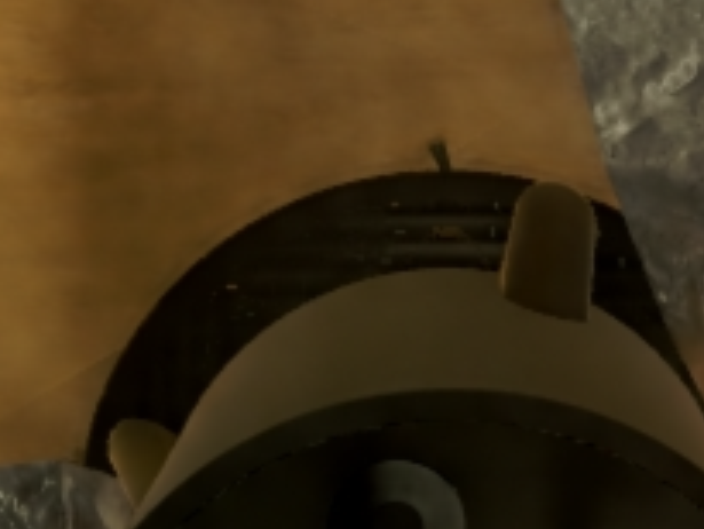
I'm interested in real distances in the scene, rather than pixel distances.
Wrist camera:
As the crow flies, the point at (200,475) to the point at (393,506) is 2.8 inches.
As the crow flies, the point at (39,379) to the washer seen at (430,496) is 2.3 inches.
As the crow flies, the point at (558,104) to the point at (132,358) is 2.7 inches.
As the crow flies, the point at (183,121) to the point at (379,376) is 2.8 inches.
